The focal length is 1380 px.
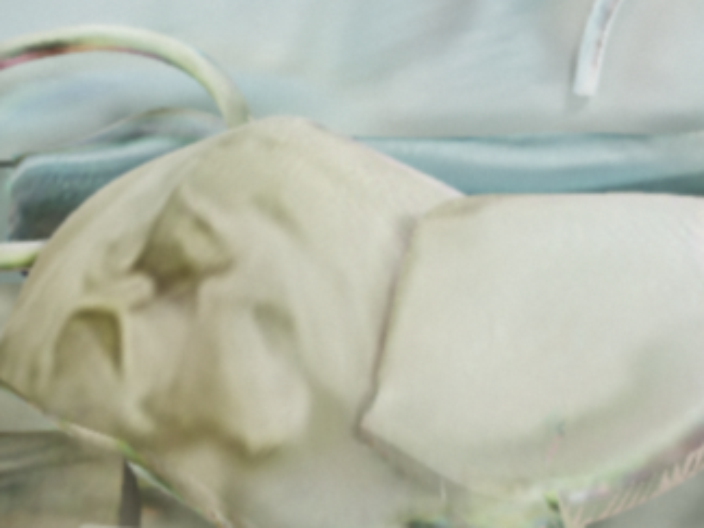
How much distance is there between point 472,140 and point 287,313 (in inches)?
3.90

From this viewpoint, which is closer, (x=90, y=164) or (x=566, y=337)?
(x=566, y=337)

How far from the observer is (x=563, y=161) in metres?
0.339

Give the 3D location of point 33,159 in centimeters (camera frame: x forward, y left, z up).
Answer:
(36.5, 8.3, 2.7)

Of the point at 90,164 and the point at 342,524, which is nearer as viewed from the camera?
the point at 342,524

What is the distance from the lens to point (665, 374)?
245 mm

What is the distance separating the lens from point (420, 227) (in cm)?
26.0

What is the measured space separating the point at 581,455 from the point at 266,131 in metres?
0.101

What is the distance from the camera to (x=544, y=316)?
9.74 inches

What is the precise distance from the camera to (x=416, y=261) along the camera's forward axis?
25.4cm

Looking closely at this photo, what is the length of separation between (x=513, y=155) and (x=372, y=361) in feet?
0.340

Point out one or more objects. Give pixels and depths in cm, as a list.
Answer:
- beige dishcloth (476, 344): 24.6 cm

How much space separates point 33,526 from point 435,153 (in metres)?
0.136

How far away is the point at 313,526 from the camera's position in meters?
0.251

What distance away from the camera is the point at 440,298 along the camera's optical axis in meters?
0.249

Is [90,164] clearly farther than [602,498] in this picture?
Yes

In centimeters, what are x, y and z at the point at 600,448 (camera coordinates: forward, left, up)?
(24.5, -4.5, -3.3)

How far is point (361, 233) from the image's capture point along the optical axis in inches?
10.55
